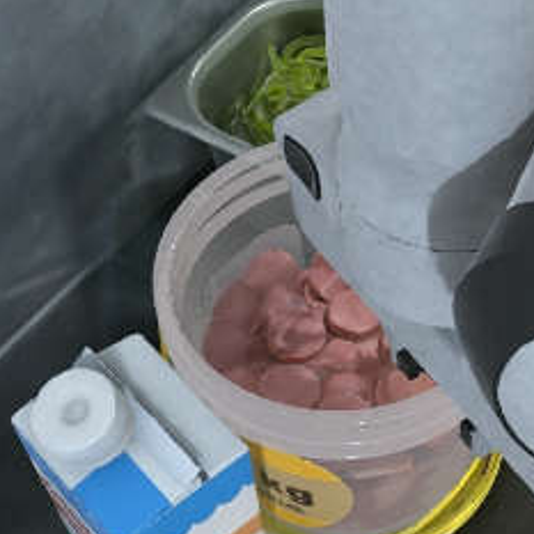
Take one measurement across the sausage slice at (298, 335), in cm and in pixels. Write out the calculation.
Actual size: about 3.3 cm
Endpoints: (268, 335), (325, 335)
Size in pixels = 325 - 268 = 57 px
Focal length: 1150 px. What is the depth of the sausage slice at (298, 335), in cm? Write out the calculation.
Depth = focal length * actual size / size in pixels = 1150 * 3.3 / 57 = 66.6 cm
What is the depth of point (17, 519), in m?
0.688
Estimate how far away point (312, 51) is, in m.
0.792
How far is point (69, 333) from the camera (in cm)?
76.2
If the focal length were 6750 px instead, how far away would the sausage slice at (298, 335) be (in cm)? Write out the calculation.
Depth = focal length * actual size / size in pixels = 6750 * 3.3 / 57 = 390.8 cm
